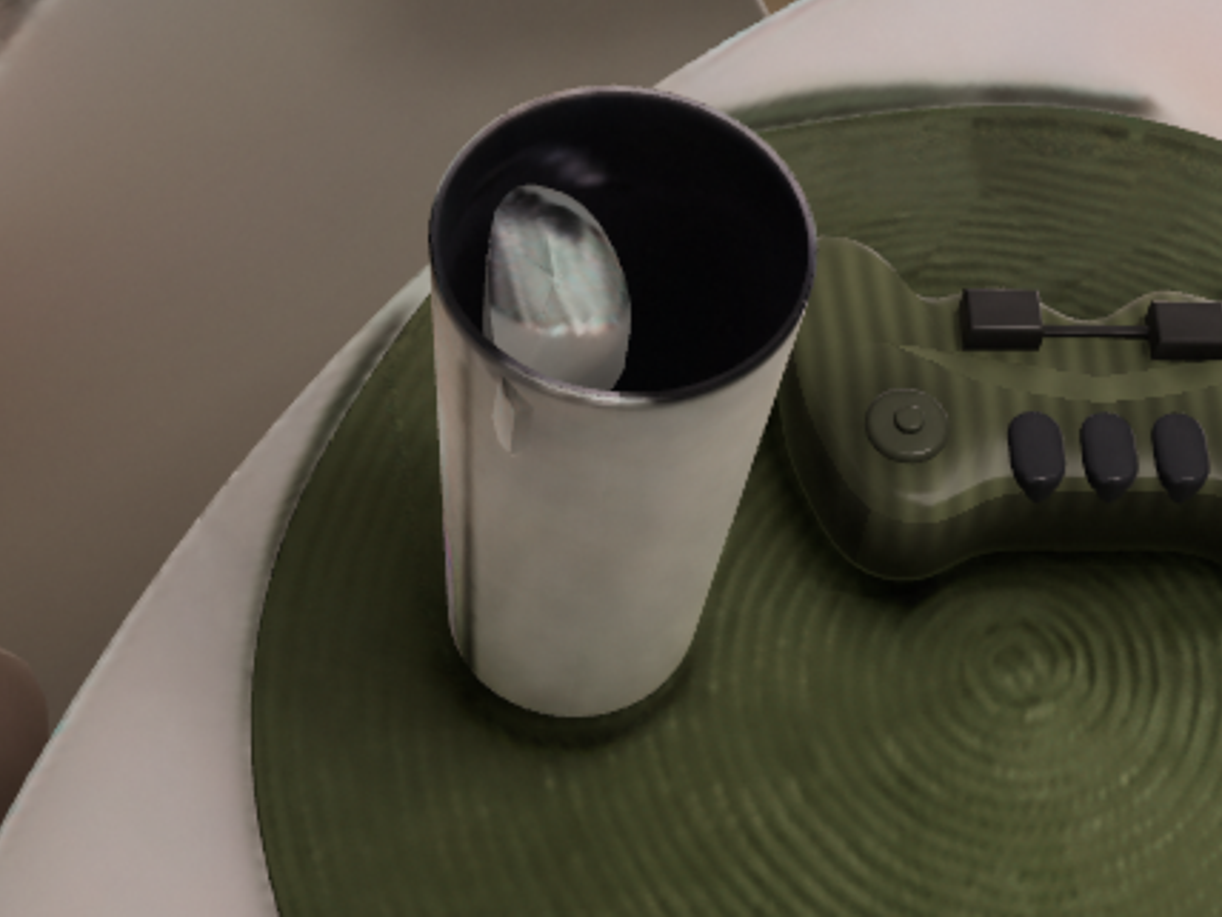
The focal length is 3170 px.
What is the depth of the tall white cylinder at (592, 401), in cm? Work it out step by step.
Real size ≈ 7.4 cm
Opposite edges: (437, 401), (773, 401)
Size in pixels = 773 - 437 = 336 px
Distance = focal length * real size / size in pixels = 3170 * 7.4 / 336 = 69.8 cm
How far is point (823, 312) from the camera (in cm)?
83.1
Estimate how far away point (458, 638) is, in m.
0.784
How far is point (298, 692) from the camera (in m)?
0.775
